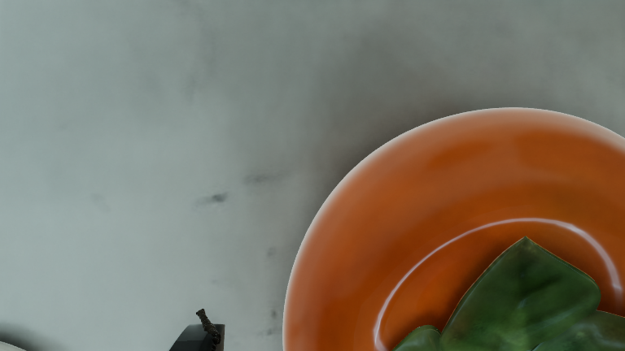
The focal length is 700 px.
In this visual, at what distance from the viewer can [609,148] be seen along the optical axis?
114 millimetres

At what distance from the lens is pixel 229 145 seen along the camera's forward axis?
16.4 cm

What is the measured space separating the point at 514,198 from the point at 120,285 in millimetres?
97

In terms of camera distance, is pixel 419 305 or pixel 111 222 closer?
pixel 419 305

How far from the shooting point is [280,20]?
0.163m

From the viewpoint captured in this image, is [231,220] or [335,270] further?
[231,220]

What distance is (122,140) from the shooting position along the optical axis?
162 mm

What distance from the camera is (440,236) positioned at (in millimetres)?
110

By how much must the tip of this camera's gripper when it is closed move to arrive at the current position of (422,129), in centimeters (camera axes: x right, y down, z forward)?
(-1.7, -4.3, 0.5)

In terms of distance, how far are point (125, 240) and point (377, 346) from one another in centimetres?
7.4

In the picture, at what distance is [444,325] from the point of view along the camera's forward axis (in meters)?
0.116

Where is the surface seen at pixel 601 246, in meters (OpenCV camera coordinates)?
(0.045, 0.011, 0.111)

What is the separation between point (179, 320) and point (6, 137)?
5.8 cm

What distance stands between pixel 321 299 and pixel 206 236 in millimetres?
56

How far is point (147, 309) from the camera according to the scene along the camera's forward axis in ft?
0.541

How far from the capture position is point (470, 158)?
0.111 m

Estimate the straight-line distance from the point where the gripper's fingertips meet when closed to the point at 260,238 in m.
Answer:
0.070

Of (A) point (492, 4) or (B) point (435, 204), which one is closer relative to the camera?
(B) point (435, 204)

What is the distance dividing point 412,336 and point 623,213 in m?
0.038

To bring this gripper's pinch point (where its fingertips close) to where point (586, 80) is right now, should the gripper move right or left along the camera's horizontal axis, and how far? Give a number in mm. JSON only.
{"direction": "right", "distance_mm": 29}

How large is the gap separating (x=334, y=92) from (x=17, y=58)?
0.238 ft

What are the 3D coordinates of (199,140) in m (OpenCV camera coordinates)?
(-0.026, -0.008, 0.163)

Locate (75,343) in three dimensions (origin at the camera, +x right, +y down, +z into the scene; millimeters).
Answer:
(-55, 39, 164)

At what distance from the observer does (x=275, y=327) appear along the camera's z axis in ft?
0.547
